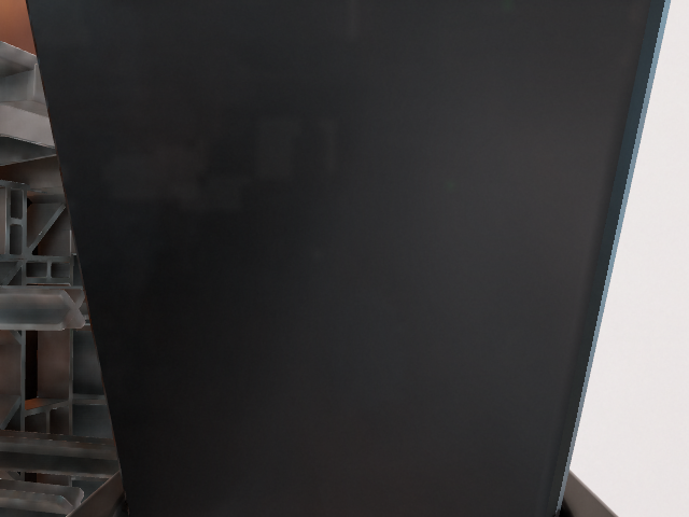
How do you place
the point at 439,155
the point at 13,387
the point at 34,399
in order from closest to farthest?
the point at 439,155 → the point at 13,387 → the point at 34,399

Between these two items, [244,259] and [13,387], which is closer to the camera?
[244,259]

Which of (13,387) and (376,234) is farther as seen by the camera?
(13,387)

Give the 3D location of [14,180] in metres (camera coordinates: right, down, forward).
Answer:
(-0.130, -0.031, 0.284)

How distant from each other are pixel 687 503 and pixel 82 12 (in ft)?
1.313

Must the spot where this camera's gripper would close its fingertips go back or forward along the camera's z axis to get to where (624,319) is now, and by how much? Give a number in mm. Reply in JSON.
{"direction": "forward", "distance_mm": 286}

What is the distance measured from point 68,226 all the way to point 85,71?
270 mm

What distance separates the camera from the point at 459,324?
0.064 metres

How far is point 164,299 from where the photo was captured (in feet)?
0.209

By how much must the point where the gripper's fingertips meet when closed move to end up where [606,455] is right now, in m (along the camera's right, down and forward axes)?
(0.140, 0.071, 0.287)

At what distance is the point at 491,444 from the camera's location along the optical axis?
0.071 m

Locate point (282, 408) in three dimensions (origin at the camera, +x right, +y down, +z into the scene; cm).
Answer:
(-0.6, 1.4, 7.0)

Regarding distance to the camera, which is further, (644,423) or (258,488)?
(644,423)

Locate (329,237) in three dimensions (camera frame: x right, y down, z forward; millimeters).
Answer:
(-1, -2, 60)

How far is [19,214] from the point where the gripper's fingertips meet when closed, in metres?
0.227

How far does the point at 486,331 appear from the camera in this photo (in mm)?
65

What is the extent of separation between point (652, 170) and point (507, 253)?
1.159ft

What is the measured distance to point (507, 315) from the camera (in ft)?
0.209

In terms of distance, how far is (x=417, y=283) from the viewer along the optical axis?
0.062m

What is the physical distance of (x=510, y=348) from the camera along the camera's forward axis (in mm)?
66

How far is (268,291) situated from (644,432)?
365 mm

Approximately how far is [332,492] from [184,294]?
27mm

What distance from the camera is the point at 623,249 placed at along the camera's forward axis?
0.382 metres

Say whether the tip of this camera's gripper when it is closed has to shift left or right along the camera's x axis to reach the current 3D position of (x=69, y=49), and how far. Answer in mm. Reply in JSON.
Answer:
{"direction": "left", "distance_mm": 20}

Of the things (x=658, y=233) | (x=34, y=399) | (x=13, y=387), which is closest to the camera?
(x=13, y=387)

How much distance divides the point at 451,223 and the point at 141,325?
0.029m

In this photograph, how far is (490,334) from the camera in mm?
65
